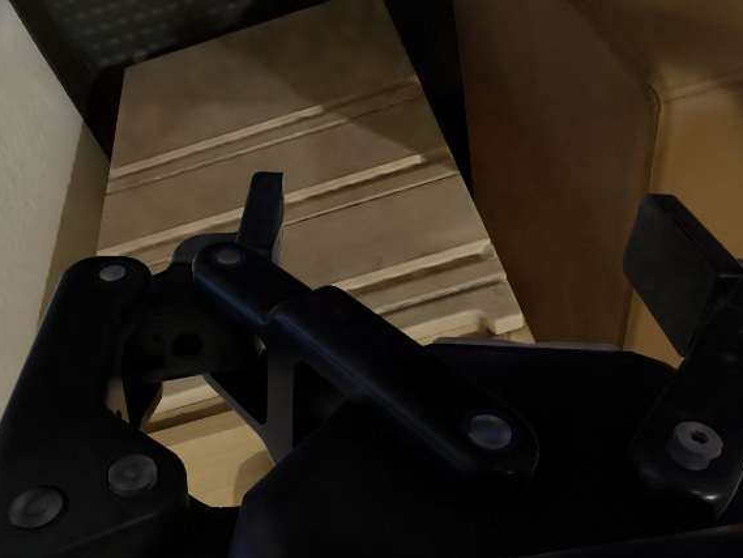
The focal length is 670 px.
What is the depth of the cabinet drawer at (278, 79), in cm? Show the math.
True span ≈ 38.2 cm
Edges: (116, 129), (402, 41)
Span in the image = √((402 - 116)² + (129 - 41)²) = 299 px
Distance from the camera = focal length · true span / span in the image = 670 · 38.2 / 299 = 85.6 cm
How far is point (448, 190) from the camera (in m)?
0.631
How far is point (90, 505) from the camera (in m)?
0.071
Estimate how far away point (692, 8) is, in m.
0.464
